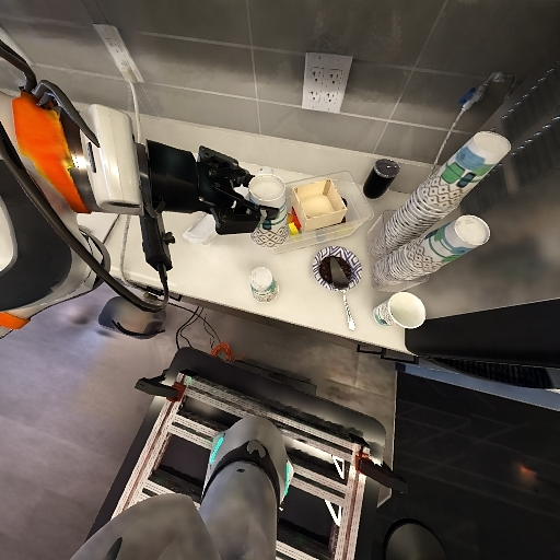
**From this photo, how wide is the white paper cup at (401, 316)?
(A) 6 cm (B) 9 cm**
(B) 9 cm

**How far apart, point to point, are the clear plastic bin at (357, 200) and the beige box at (310, 211)?
(A) 21 cm (B) 30 cm (C) 43 cm (D) 15 cm**
(D) 15 cm

**From the camera's point of view, which is nearer: the white paper cup at (401, 316) or the beige box?
(A) the white paper cup (B) the beige box**
(A) the white paper cup

**What depth does the camera see the clear plastic bin at (357, 200) at?
(A) 117 cm (B) 58 cm**
(B) 58 cm

